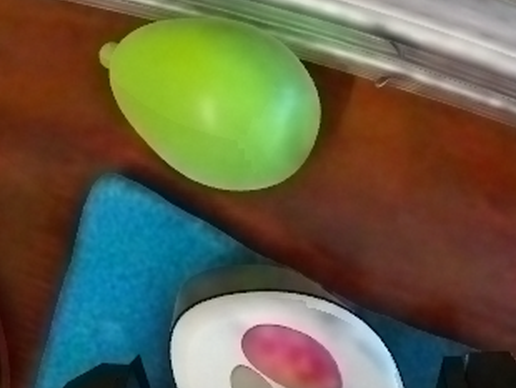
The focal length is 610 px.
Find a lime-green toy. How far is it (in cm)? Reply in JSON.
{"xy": [225, 110], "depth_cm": 8.7}
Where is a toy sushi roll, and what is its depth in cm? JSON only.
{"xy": [303, 362], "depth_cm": 8.1}
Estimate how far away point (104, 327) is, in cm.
11.3
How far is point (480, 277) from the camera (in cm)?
12.1
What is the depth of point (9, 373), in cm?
12.1
